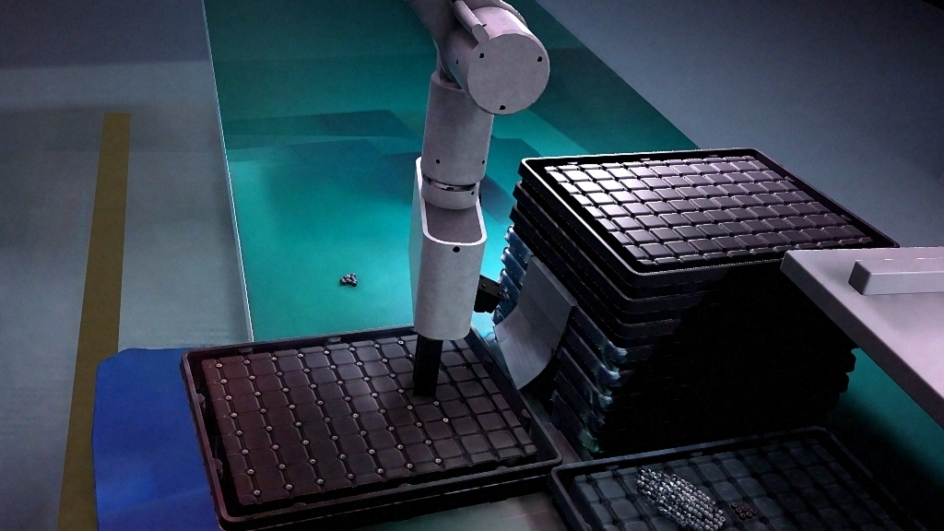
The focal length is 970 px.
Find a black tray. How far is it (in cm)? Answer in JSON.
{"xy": [473, 387], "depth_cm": 88.6}
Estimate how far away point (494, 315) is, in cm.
100.3
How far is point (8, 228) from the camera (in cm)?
242.2
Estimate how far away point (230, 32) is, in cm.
177.4
